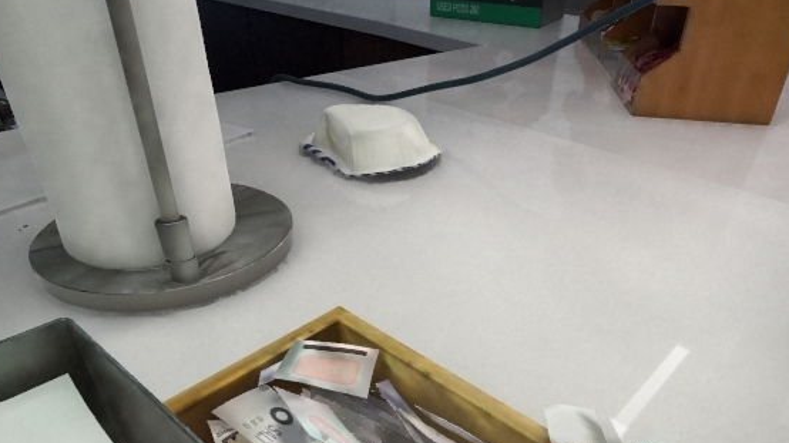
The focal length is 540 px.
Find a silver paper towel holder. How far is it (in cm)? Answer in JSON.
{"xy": [244, 262], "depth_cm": 35.0}
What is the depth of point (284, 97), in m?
0.73
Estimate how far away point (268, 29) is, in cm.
163.0
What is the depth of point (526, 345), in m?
0.32
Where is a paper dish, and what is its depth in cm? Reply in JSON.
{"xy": [395, 128], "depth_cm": 51.8}
